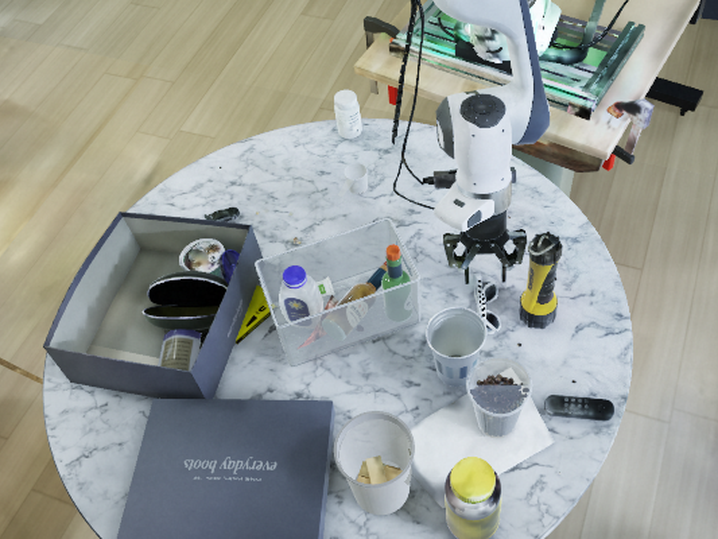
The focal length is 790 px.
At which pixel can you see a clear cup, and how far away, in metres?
(486, 402), 1.162 metres

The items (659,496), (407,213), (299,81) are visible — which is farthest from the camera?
(299,81)

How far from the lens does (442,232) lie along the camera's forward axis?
1529 millimetres

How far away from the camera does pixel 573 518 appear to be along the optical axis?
1.891 m

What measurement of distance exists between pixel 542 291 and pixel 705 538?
0.943m

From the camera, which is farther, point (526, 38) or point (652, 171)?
point (652, 171)

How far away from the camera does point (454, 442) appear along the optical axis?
4.129 ft

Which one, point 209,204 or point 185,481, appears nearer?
point 185,481

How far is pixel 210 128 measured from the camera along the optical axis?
2.856 metres

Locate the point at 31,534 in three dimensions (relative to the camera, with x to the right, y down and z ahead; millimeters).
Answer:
(-829, 670, 2011)

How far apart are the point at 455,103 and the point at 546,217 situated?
0.391m

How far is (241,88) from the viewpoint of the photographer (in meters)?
2.973

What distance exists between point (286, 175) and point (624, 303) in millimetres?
730

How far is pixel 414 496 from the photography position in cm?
121.6

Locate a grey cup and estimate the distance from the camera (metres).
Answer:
[465, 340], 1.323 metres

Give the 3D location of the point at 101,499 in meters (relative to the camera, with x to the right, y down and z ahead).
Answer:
(-0.412, 0.368, 1.269)

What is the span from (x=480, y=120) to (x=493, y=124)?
0.021 m

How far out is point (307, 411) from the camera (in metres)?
1.288

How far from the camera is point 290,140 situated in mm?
1732

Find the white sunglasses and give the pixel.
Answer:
(488, 287)
